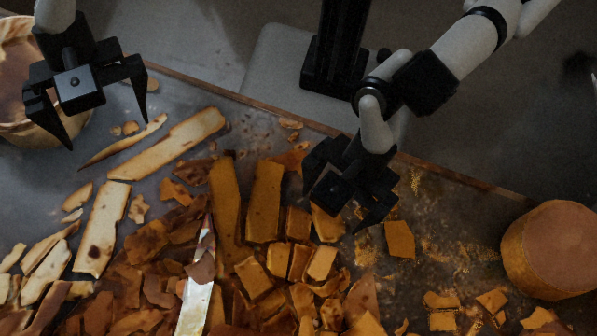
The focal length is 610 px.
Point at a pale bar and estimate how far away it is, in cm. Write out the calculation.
Position in the image: (152, 155)
Edges: (118, 180), (220, 112)
Apparent size = √((220 - 118)² + (180 - 112)²) = 123 px
Actual size ≈ 18.5 cm
Distance from the camera = focal length × actual size / apparent size = 610 × 18.5 / 123 = 91.7 cm
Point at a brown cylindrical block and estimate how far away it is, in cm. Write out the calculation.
Position in the image: (566, 240)
Edges: (548, 200), (548, 301)
Apparent size = 301 - 200 = 101 px
Actual size ≈ 14.2 cm
Distance from the camera = focal length × actual size / apparent size = 610 × 14.2 / 101 = 85.8 cm
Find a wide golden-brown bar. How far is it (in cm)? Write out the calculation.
Position in the image: (263, 214)
Edges: (249, 200), (279, 203)
Apparent size = √((279 - 249)² + (203 - 200)²) = 30 px
Actual size ≈ 4.5 cm
Distance from the camera = focal length × actual size / apparent size = 610 × 4.5 / 30 = 91.5 cm
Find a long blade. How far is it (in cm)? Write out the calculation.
Position in the image: (187, 317)
Edges: (182, 305), (207, 311)
Apparent size = √((207 - 182)² + (311 - 305)²) = 26 px
Actual size ≈ 3.4 cm
Distance from the camera = focal length × actual size / apparent size = 610 × 3.4 / 26 = 79.8 cm
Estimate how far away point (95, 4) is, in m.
1.942
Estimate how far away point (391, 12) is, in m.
1.983
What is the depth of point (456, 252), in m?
0.896
